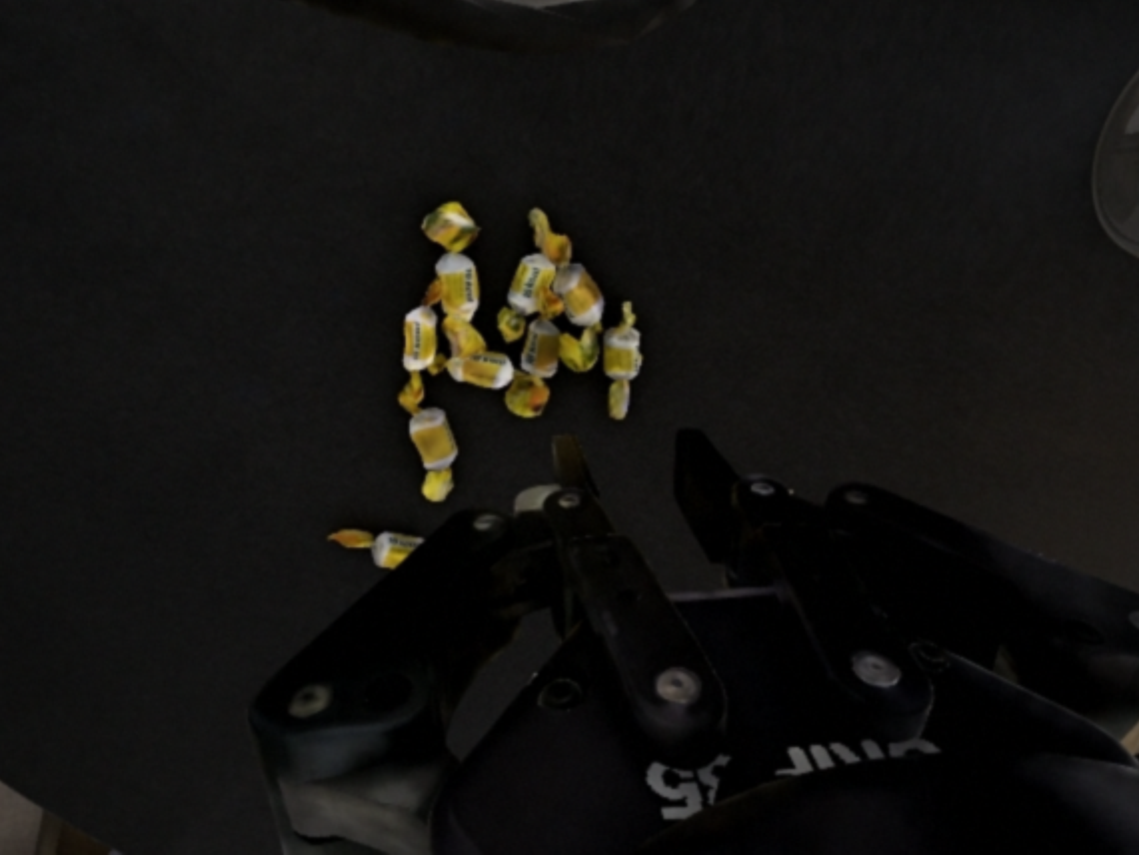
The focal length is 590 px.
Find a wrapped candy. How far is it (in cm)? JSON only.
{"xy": [544, 358], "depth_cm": 24.1}
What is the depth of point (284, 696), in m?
0.078
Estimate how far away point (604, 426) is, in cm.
27.1
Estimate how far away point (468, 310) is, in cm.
23.4
